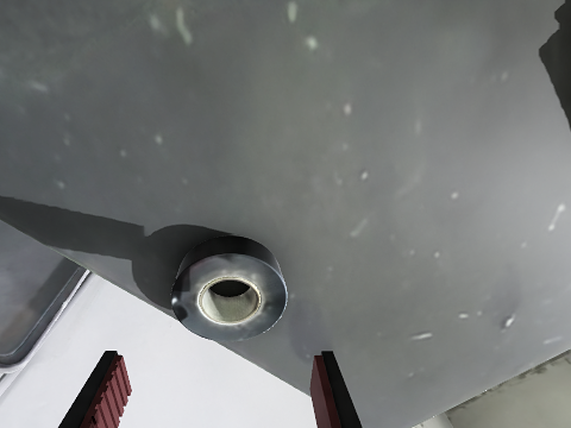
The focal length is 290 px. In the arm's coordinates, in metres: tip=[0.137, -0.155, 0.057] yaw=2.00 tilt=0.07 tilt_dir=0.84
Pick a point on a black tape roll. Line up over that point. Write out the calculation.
Black tape roll: at (238, 310)
Where the gripper would land: (227, 272)
Offset right in the image ≈ 0.007 m
Offset up in the image ≈ -0.019 m
Image right, in the arm's axes = (cos(yaw), sin(yaw)) = (cos(2.00), sin(2.00)) = (-0.416, 0.909)
Image up, in the arm's axes = (-sin(yaw), cos(yaw)) = (-0.909, -0.416)
Move = offset right × image right + offset up × image up = 0.007 × (-0.416, 0.909) + (-0.019) × (-0.909, -0.416) = (0.014, 0.014) m
New position = tip + move = (0.137, -0.155) + (0.014, 0.014) = (0.151, -0.141) m
Distance to move = √(0.014² + 0.014²) = 0.01980 m
Lined up to begin with (within 0.02 m)? 0.01980 < 0.02, so yes
